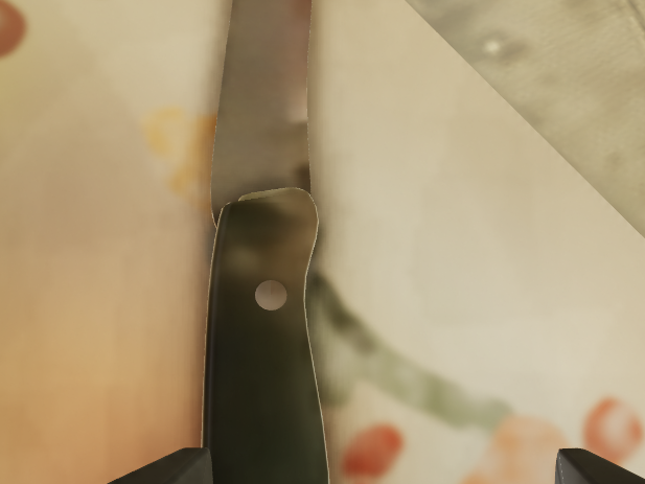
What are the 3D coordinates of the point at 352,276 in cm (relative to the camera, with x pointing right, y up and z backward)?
(0.6, -0.7, -18.0)

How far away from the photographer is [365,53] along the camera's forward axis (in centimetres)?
20.1

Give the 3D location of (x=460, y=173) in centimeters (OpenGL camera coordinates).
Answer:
(2.9, 1.4, -19.2)

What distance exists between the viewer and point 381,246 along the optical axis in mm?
183

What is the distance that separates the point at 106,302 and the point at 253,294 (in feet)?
0.096

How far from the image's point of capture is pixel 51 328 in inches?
6.68

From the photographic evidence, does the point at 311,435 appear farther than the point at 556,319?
No

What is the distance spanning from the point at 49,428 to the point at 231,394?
33mm

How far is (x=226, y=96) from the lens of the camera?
18.6cm

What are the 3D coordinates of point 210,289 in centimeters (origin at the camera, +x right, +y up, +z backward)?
(-1.9, -0.8, -16.2)

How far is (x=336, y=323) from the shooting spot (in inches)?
6.93

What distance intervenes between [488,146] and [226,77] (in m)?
0.056

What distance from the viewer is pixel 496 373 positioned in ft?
0.577

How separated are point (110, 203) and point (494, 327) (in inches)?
3.04

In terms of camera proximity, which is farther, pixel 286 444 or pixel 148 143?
pixel 148 143

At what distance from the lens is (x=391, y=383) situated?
173 mm

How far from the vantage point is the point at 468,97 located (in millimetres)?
200

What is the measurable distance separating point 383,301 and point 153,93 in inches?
2.47

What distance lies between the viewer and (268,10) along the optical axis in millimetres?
197

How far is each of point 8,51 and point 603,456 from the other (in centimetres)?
14.0
